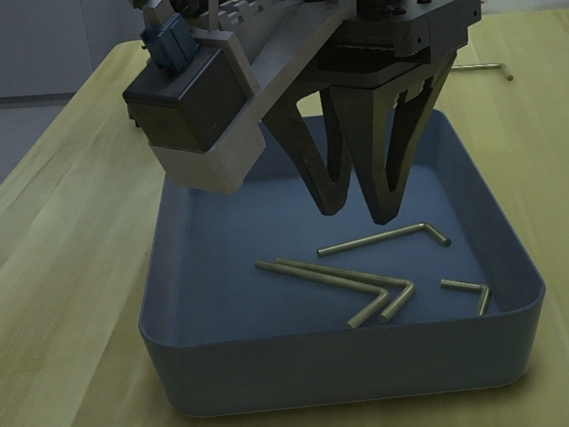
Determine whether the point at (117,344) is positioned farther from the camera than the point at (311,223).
No
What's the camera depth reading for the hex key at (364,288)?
About 49.0 cm
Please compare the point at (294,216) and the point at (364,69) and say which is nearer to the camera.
The point at (364,69)
